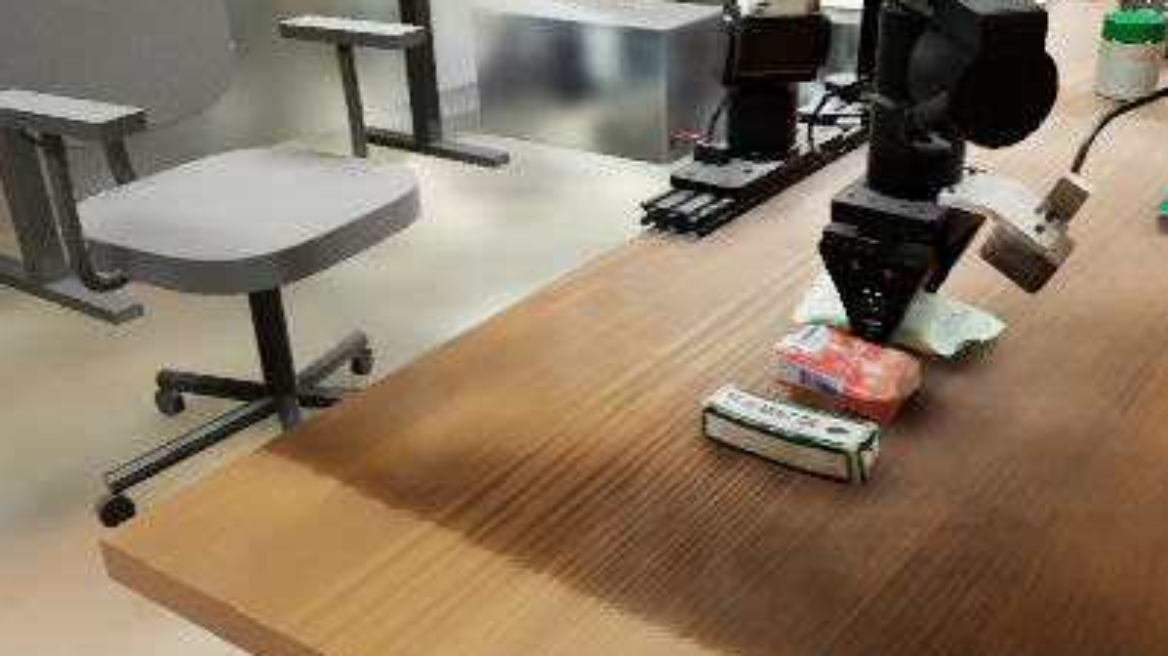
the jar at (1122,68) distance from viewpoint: 1235 mm.
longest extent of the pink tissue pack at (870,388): 82 mm.
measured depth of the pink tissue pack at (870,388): 641 mm.
